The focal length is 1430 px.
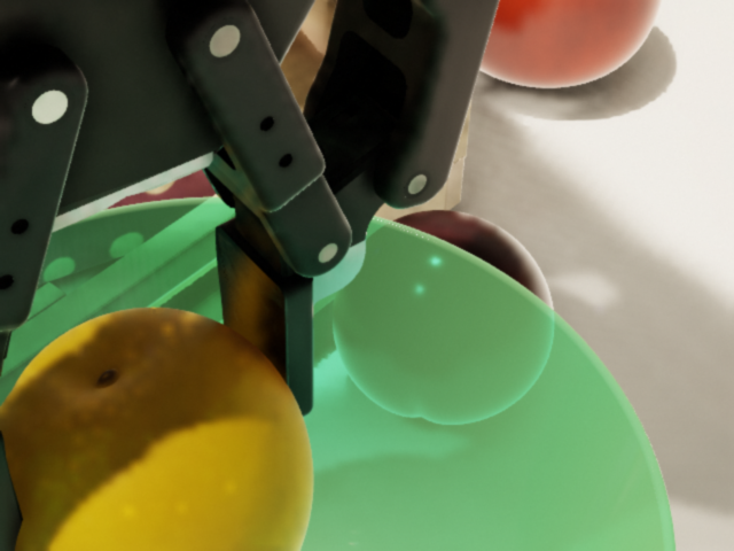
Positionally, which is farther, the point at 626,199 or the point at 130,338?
the point at 626,199

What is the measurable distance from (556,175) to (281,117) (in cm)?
23.6

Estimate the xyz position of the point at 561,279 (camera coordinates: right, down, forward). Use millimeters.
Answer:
(54, 1, 397)

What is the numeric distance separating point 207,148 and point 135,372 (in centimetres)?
4.9

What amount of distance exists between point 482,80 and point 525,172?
0.049 metres

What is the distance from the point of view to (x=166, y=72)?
0.195 m

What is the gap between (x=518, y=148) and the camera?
44.0 cm

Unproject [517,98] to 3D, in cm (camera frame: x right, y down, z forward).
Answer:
(4.9, -5.7, 45.9)

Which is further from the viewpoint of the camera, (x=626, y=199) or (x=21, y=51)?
(x=626, y=199)

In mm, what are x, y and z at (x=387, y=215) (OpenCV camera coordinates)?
(5, -16, 388)

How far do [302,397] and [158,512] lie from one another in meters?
0.045

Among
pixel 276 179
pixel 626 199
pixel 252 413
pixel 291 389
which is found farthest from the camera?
pixel 626 199

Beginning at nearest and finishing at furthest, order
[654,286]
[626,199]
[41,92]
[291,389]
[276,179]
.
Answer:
[41,92]
[276,179]
[291,389]
[654,286]
[626,199]

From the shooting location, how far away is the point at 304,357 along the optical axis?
256 millimetres

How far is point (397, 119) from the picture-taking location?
252 millimetres

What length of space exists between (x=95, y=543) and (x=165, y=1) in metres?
0.090

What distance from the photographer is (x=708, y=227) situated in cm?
41.5

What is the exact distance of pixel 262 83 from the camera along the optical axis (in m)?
0.199

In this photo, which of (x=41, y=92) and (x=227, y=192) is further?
(x=227, y=192)

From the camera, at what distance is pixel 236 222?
0.250 meters

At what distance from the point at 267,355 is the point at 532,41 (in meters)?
0.207

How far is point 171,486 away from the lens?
0.746ft

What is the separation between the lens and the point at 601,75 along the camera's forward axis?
0.454 meters
